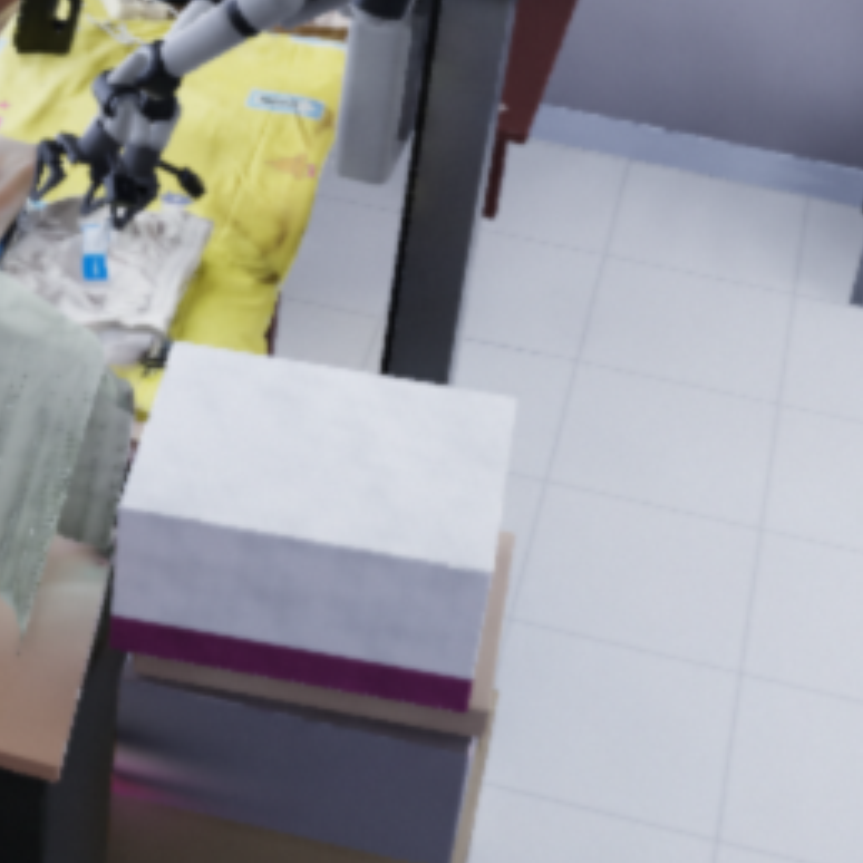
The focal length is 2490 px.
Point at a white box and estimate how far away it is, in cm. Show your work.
Location: (269, 553)
Edge pixels: (124, 494), (494, 556)
Apparent span = sqrt((494 - 124)^2 + (556 - 494)^2) = 375 px
Actual span: about 45.9 cm
Distance = focal length * actual span / apparent span = 2490 * 45.9 / 375 = 304.8 cm
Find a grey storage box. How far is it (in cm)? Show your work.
Location: (249, 767)
Edge pixels: (117, 721), (464, 803)
Apparent span = sqrt((464 - 117)^2 + (803 - 721)^2) = 357 px
Actual span: about 46.2 cm
Distance = focal length * actual span / apparent span = 2490 * 46.2 / 357 = 322.2 cm
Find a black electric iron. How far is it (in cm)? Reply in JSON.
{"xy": [31, 38], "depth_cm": 431.0}
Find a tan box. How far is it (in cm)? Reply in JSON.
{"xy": [473, 727], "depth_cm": 316.0}
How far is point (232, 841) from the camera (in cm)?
336.3
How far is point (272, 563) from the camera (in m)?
3.056
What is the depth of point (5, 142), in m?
3.894
